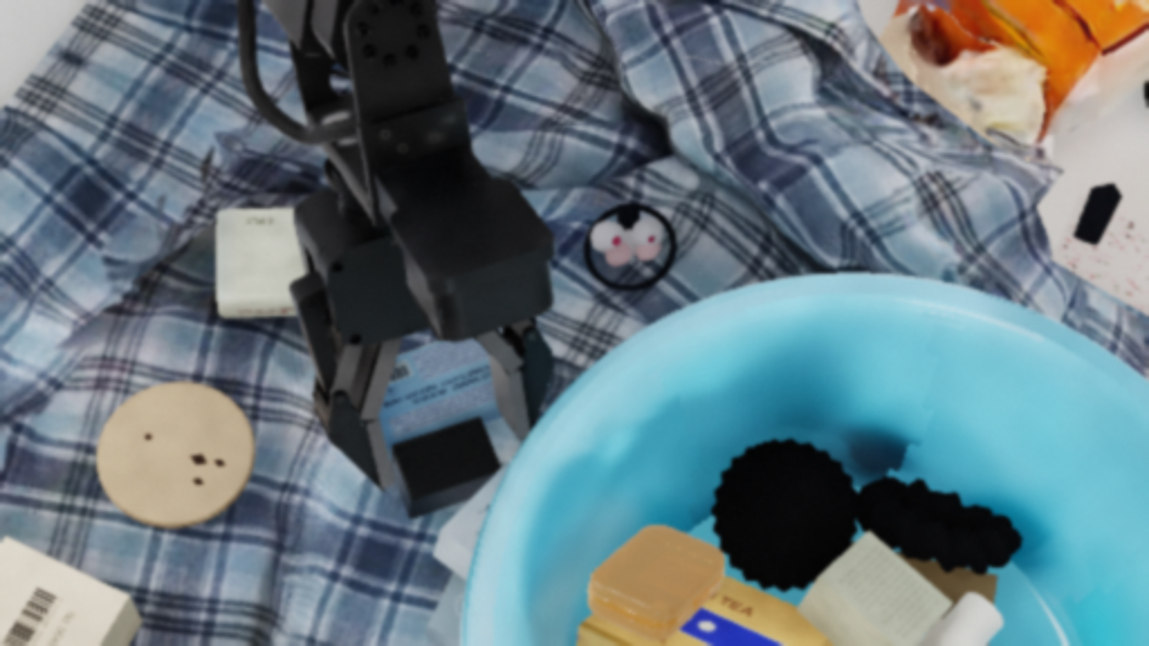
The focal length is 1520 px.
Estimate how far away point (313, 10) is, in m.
0.549
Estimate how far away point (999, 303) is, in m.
0.633
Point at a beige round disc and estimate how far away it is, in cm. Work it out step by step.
Location: (169, 431)
Edge pixels: (97, 455), (255, 455)
Apparent size = 255 - 97 = 158 px
Real size ≈ 7.1 cm
Distance from the camera = focal length · real size / apparent size = 1520 · 7.1 / 158 = 68.3 cm
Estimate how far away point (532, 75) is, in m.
0.794
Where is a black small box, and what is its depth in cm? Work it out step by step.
Location: (463, 447)
Edge pixels: (432, 430), (457, 502)
Apparent size = √((457 - 432)² + (502 - 430)²) = 76 px
Real size ≈ 3.7 cm
Distance from the camera = focal length · real size / apparent size = 1520 · 3.7 / 76 = 74.0 cm
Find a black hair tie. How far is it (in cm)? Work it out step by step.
Location: (649, 238)
Edge pixels: (598, 280), (662, 215)
Apparent size = √((662 - 598)² + (280 - 215)²) = 91 px
Real size ≈ 4.9 cm
Distance from the camera = focal length · real size / apparent size = 1520 · 4.9 / 91 = 81.8 cm
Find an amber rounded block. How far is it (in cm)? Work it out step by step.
Location: (640, 582)
Edge pixels: (621, 547), (691, 616)
Apparent size = √((691 - 621)² + (616 - 547)²) = 98 px
Real size ≈ 4.3 cm
Distance from the camera = focal length · real size / apparent size = 1520 · 4.3 / 98 = 66.7 cm
